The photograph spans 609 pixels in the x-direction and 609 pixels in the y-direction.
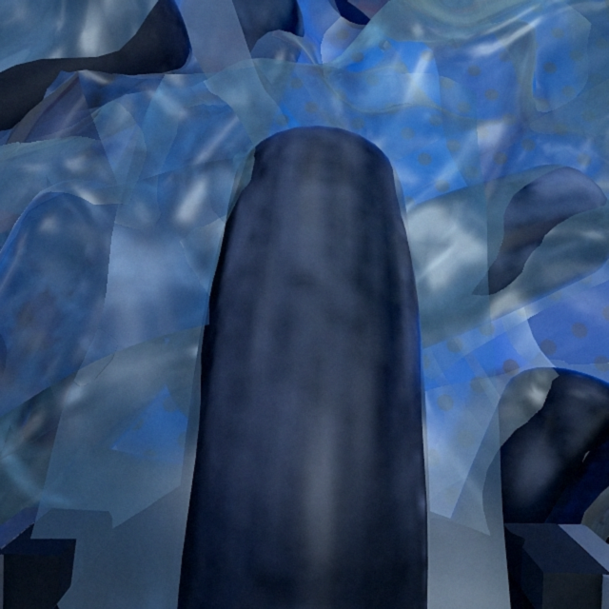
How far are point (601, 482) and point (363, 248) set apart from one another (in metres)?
0.074

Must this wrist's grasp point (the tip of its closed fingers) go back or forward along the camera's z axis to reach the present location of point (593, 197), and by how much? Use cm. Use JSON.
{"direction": "forward", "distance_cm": 3.6}

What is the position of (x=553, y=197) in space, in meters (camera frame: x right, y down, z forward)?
(0.067, -0.029, 0.120)

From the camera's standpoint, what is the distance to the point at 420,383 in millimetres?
82

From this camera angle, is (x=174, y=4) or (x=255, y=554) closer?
(x=255, y=554)

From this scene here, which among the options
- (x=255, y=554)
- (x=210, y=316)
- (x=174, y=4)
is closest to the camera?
(x=255, y=554)

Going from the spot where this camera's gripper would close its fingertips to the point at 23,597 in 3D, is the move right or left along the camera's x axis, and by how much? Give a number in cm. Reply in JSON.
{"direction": "left", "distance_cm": 4.1}

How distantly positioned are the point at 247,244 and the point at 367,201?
0.96 inches

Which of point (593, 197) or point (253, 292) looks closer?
point (253, 292)

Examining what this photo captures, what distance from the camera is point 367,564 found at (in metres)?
0.063

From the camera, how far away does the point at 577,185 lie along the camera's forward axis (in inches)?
4.77

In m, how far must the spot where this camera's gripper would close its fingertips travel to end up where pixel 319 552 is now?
0.025

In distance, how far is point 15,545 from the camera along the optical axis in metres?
0.068

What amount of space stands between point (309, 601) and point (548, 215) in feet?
0.354

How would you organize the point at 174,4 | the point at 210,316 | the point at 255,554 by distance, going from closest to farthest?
the point at 255,554 < the point at 210,316 < the point at 174,4

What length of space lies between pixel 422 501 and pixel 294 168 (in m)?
0.064

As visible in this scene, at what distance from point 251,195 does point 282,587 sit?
2.63 inches

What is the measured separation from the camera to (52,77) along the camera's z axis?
3.93 inches

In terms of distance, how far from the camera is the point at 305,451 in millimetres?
66

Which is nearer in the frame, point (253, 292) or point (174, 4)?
point (253, 292)

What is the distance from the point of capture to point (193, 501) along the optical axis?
0.236 feet

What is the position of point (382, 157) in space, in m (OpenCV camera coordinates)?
(0.016, -0.031, 0.095)

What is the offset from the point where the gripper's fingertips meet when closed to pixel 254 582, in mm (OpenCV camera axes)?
(-6, -8, -22)

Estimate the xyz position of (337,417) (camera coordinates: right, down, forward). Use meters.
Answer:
(0.005, 0.017, 0.068)

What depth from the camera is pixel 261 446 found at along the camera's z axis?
68 mm

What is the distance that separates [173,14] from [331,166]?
0.191 ft

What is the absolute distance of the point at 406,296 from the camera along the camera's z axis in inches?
3.34
